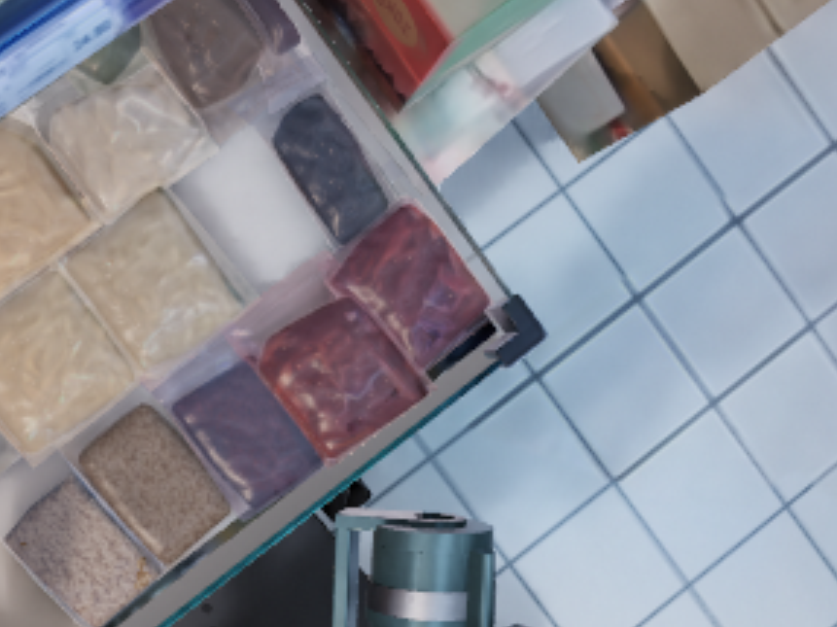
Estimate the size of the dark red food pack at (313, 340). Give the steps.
Actual size ≈ 14.8 cm
Endpoints: (271, 287), (382, 428)
Size in the image = √((382 - 271)² + (428 - 287)²) = 179 px
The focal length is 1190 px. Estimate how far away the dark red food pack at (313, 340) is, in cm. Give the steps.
Distance from the camera = focal length · actual size / size in the image = 1190 · 14.8 / 179 = 98.4 cm
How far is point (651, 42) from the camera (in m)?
1.292
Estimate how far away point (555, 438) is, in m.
1.848
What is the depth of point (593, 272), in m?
1.858
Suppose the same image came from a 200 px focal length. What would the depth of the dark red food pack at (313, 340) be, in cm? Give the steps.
Distance from the camera = focal length · actual size / size in the image = 200 · 14.8 / 179 = 16.5 cm
